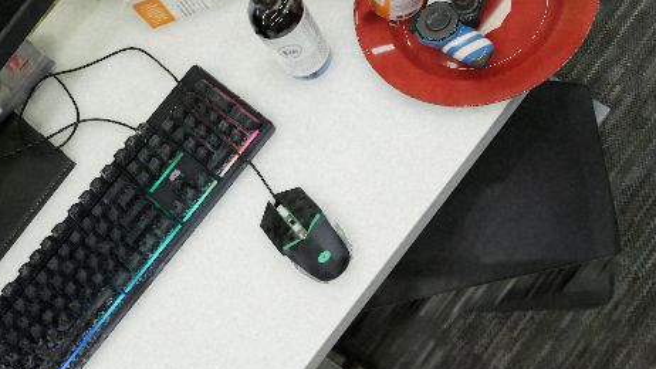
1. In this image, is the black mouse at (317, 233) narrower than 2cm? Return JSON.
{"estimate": false}
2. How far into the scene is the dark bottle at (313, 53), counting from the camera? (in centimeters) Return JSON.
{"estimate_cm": 66.7}
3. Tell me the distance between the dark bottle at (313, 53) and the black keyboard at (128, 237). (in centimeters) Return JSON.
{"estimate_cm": 28.1}
